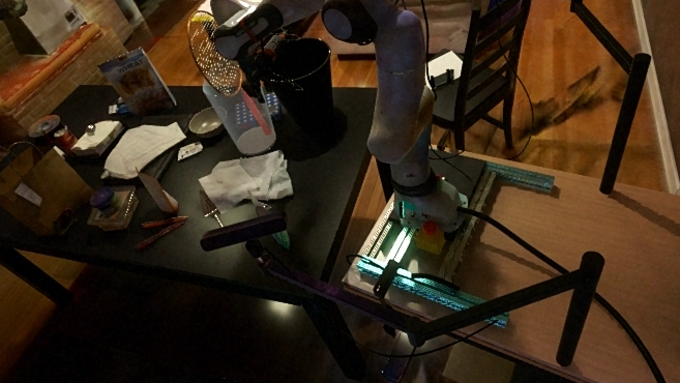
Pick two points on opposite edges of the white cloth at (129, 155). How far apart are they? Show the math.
True span ≈ 33.6 cm
Edges: (101, 177), (168, 125)
Span in pixels = √((168 − 101)² + (177 − 125)²) = 85 px
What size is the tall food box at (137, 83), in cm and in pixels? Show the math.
True span ≈ 30.9 cm
Edges: (119, 55), (156, 113)
Span in pixels = √((156 − 119)² + (113 − 55)²) = 69 px
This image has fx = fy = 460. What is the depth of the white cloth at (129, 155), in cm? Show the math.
Depth = focal length × true span ÷ span in pixels = 460 × 33.6 ÷ 85 = 181.8 cm
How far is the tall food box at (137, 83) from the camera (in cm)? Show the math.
Depth = focal length × true span ÷ span in pixels = 460 × 30.9 ÷ 69 = 206.0 cm
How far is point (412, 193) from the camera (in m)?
1.271
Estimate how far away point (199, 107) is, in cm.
210.9
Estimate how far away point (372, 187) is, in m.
2.549
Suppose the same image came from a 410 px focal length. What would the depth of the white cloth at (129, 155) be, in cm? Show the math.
Depth = focal length × true span ÷ span in pixels = 410 × 33.6 ÷ 85 = 162.1 cm
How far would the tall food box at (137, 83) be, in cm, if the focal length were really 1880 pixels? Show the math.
Depth = focal length × true span ÷ span in pixels = 1880 × 30.9 ÷ 69 = 841.9 cm
